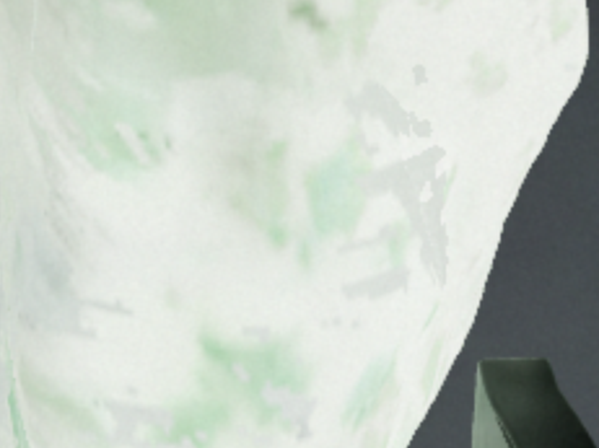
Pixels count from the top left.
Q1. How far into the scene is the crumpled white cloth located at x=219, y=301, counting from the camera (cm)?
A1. approx. 17.5 cm

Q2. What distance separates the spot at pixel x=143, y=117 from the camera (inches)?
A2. approx. 6.7 in

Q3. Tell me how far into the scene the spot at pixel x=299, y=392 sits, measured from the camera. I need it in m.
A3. approx. 0.181 m

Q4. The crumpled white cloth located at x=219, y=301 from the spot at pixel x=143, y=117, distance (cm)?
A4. approx. 2.6 cm

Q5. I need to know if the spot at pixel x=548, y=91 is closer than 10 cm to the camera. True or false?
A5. false

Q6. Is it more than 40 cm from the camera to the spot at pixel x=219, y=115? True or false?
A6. false

